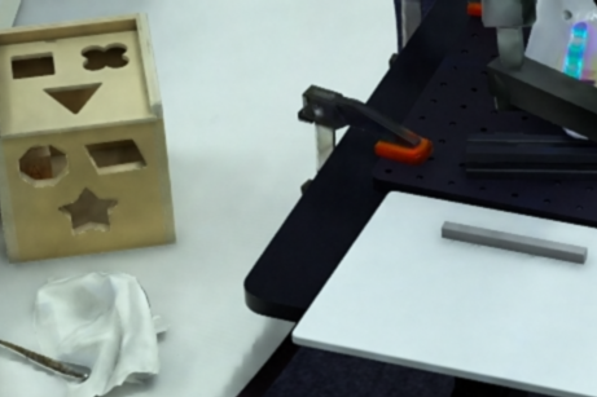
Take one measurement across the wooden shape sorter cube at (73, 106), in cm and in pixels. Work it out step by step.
Actual size ≈ 19.7 cm
Opposite edges: (64, 20), (90, 253)
Size in the image = √((90 − 64)² + (253 − 20)²) = 234 px
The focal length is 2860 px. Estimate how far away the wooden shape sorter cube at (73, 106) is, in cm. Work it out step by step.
Distance from the camera = focal length × actual size / size in the image = 2860 × 19.7 / 234 = 240.8 cm
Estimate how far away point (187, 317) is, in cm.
230.6
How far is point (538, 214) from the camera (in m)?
2.142
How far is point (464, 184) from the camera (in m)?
2.167
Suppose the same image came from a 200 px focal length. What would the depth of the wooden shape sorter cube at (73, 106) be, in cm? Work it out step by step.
Distance from the camera = focal length × actual size / size in the image = 200 × 19.7 / 234 = 16.8 cm
